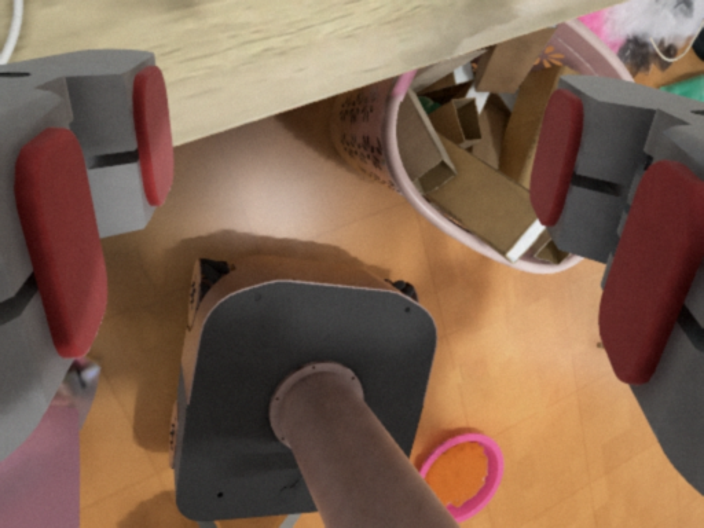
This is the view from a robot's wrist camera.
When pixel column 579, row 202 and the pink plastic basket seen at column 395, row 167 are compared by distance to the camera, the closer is pixel column 579, row 202.
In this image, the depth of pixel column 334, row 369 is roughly 994 mm.
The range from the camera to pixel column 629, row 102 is 105 mm.
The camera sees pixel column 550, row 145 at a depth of 127 mm.
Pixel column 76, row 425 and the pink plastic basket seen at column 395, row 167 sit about 814 mm from each other.
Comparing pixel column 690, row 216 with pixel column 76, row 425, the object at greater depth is pixel column 76, row 425.
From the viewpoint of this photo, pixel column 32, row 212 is 60 mm away.
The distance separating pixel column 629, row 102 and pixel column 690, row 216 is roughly 54 mm.
